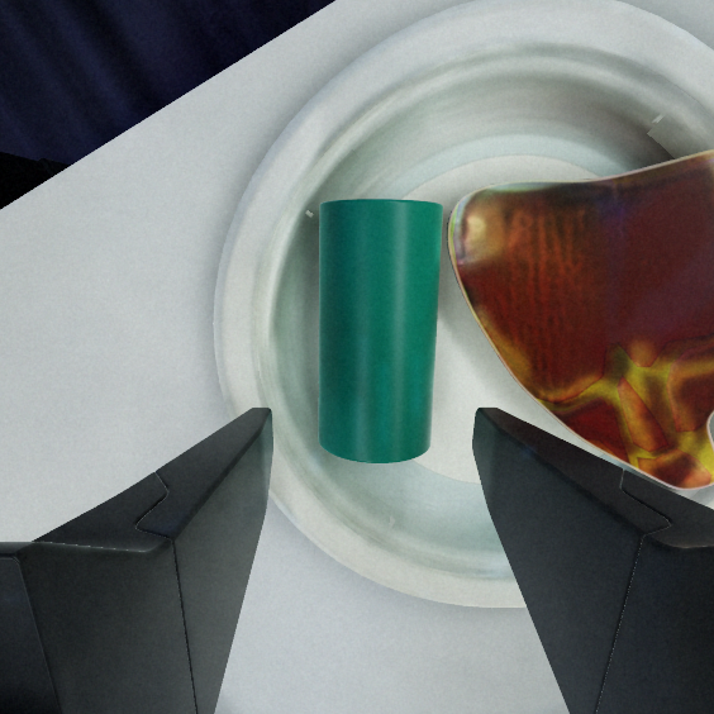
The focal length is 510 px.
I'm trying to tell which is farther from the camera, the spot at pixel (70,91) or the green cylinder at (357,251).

The spot at pixel (70,91)

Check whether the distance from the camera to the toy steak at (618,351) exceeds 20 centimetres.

No

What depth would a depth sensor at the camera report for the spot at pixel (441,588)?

14.0 centimetres

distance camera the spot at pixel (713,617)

5.0 centimetres

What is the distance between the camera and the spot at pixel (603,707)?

6.8 centimetres

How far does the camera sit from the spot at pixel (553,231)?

12.0 centimetres

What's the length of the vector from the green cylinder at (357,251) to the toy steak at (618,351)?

6.8 centimetres

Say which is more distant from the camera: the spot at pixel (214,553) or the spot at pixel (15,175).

The spot at pixel (15,175)

